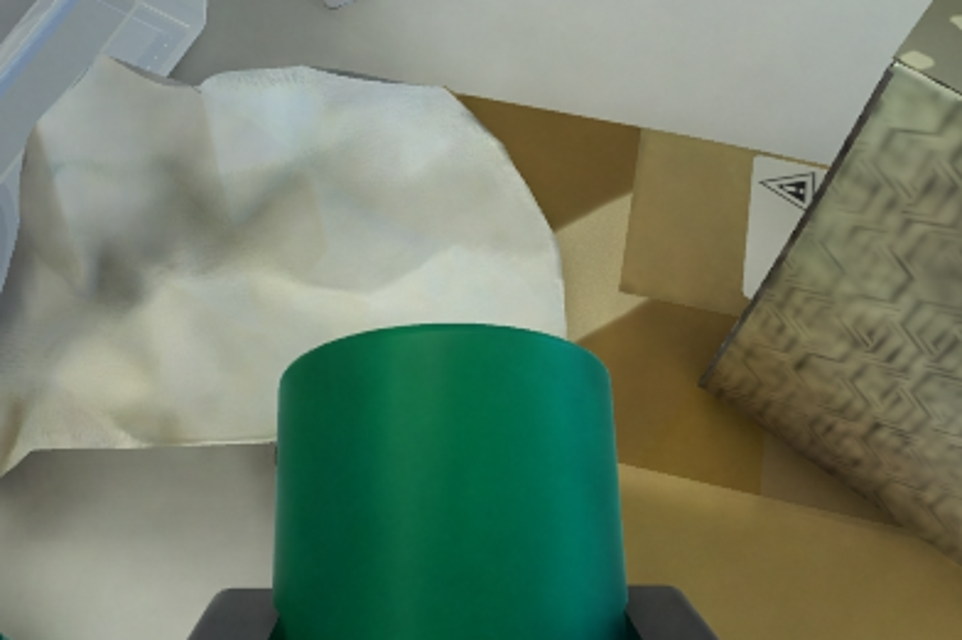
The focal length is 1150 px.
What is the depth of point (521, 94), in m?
0.40
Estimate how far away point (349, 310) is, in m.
0.30
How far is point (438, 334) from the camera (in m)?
0.09
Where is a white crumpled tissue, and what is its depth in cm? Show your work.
Pixel: (239, 190)
Opposite edges: (5, 280), (525, 182)
Size in the image = √((525 − 5)² + (280 − 182)²) = 529 px
Actual size ≈ 15.6 cm
Distance from the camera = focal length × actual size ÷ size in the image = 1150 × 15.6 ÷ 529 = 33.9 cm
